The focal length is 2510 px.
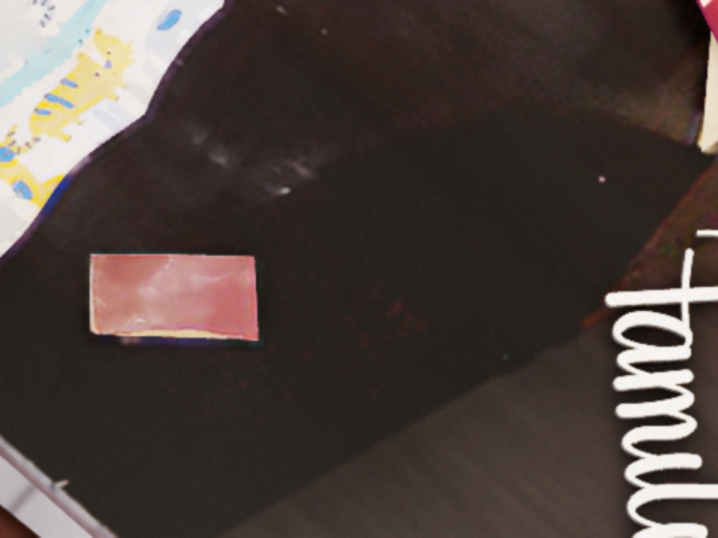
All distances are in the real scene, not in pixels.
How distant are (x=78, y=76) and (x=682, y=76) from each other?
0.804 ft

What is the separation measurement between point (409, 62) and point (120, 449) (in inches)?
7.73

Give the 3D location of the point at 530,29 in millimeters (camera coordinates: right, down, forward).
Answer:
(70, -98, 1025)

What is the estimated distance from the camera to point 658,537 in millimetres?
972

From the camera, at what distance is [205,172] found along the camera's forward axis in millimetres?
996

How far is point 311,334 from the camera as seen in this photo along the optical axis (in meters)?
0.984

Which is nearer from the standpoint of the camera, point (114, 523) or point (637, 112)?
point (114, 523)

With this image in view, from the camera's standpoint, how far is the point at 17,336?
97.2cm

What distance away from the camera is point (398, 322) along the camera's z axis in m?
0.988

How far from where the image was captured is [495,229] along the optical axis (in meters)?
1.002

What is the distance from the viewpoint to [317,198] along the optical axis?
998mm

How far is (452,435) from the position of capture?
0.979 meters

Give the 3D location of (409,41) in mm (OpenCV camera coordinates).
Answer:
(20, -92, 1019)

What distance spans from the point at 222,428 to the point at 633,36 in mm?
235

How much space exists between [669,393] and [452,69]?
15.7 centimetres
